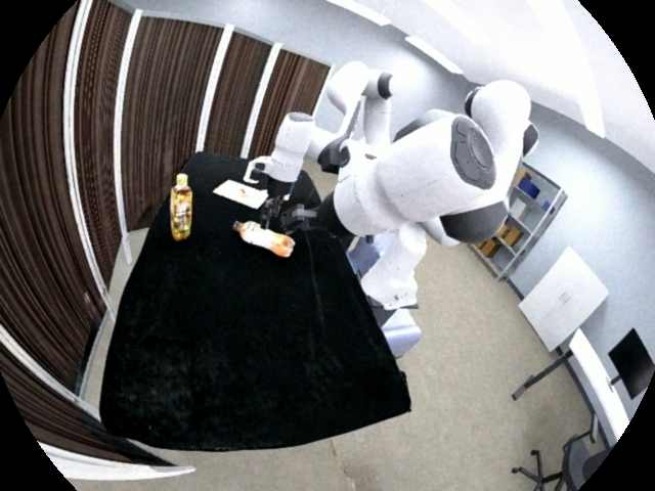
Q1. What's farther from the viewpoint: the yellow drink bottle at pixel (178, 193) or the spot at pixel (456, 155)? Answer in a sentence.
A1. Of the two, the yellow drink bottle at pixel (178, 193) and the spot at pixel (456, 155), the farther is the yellow drink bottle at pixel (178, 193).

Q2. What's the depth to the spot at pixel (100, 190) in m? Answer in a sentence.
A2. In this image, the depth of the spot at pixel (100, 190) is roughly 0.71 m.

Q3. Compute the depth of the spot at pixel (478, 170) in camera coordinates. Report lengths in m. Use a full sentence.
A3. The camera's distance to the spot at pixel (478, 170) comes out to 0.16 m.

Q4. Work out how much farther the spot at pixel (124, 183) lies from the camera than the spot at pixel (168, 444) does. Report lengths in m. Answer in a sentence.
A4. The spot at pixel (124, 183) sits deeper in the scene than the spot at pixel (168, 444), by 0.71 m.

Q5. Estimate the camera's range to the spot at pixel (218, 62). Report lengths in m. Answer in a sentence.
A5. The picture puts the spot at pixel (218, 62) at a depth of 0.94 m.

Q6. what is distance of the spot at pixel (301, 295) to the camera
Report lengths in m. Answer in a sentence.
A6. The depth at the spot at pixel (301, 295) is 0.68 m.

